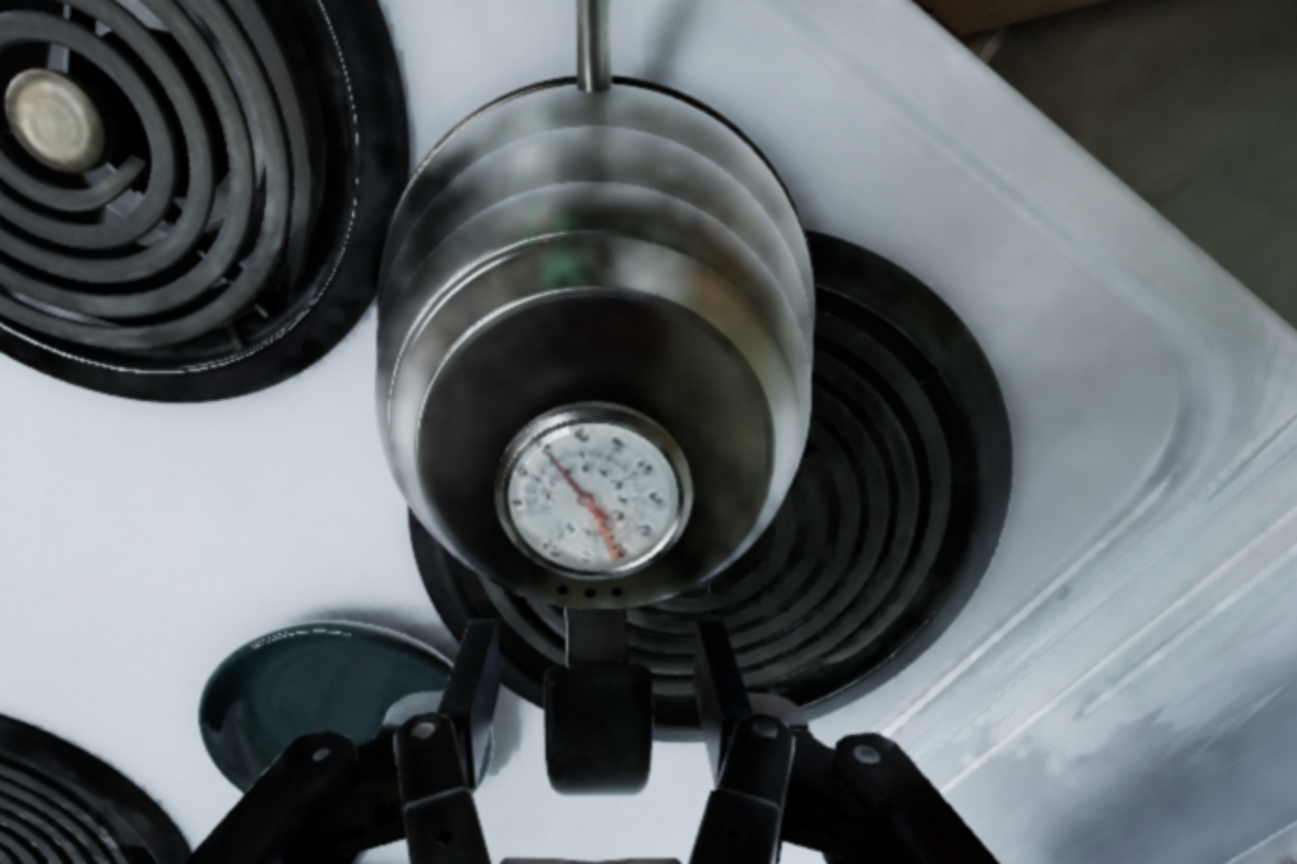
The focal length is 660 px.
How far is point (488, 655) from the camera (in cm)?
16.3
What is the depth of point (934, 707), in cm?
31.8
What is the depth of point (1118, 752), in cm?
27.8
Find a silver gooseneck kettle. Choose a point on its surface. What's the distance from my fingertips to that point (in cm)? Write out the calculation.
Where the fingertips would meet: at (596, 643), depth ≈ 18.2 cm
Silver gooseneck kettle: at (701, 193), depth ≈ 14.3 cm
Ahead = object depth - fingertip depth = 14.3 - 18.2 = -3.9 cm
Right of the fingertips ≈ 2.3 cm
Down from the fingertips ≈ -10.9 cm
Distance = sqrt(ahead^2 + right^2 + down^2) = sqrt((-3.9)^2 + 2.3^2 + (-10.9)^2) = 11.8 cm
